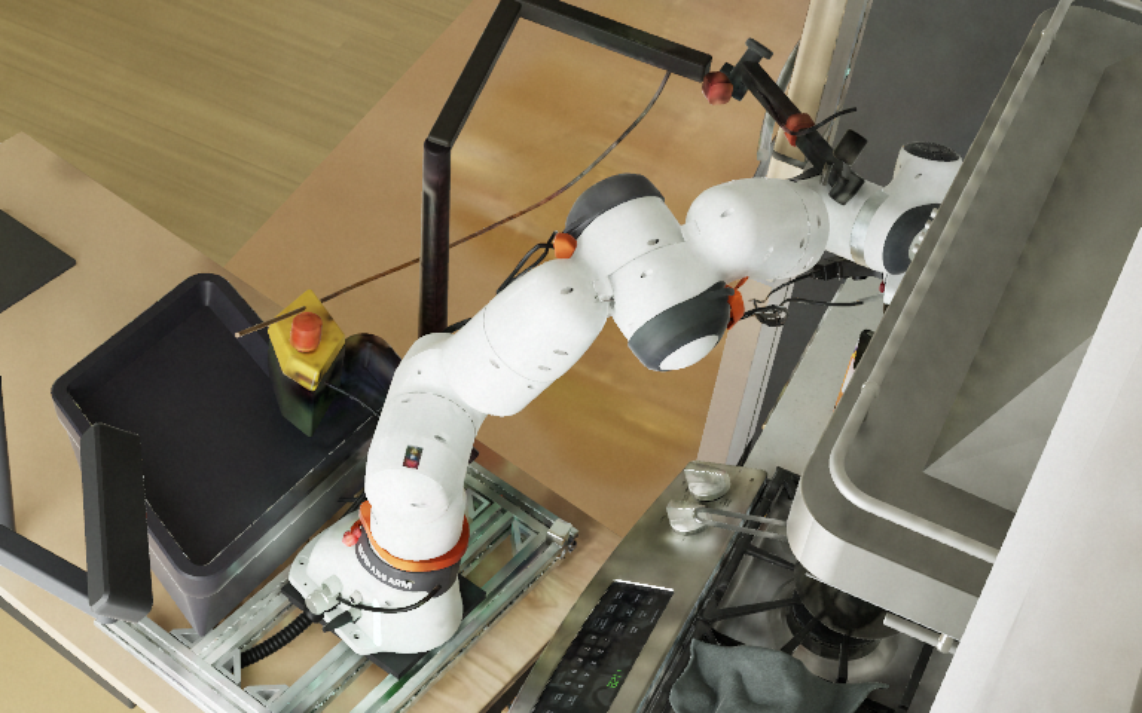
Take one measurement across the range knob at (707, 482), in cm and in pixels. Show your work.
Physical size ≈ 5.6 cm
Edges: (686, 482), (730, 482)
Apparent size = 730 - 686 = 44 px
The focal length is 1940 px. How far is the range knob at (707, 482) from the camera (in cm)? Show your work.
Depth = focal length · physical size / apparent size = 1940 · 5.6 / 44 = 246.9 cm
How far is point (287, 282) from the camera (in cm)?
393.7
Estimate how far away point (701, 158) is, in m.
4.381
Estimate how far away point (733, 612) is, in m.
2.275
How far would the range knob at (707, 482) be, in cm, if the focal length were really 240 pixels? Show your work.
Depth = focal length · physical size / apparent size = 240 · 5.6 / 44 = 30.5 cm
